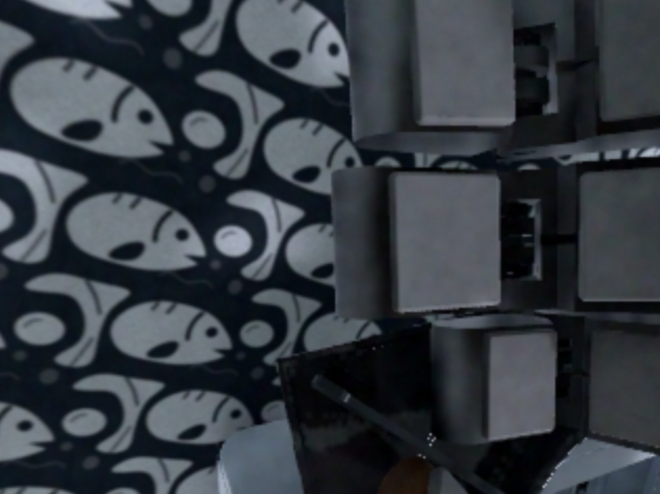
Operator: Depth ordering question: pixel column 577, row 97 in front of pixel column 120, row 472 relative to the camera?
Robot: Yes
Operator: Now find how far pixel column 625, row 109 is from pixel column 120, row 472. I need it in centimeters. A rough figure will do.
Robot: 21
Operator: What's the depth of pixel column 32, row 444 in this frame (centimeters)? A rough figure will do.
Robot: 18
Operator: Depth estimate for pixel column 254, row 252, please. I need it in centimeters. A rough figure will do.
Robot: 20
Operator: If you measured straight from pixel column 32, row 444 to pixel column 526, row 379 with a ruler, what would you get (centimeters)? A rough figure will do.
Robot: 18
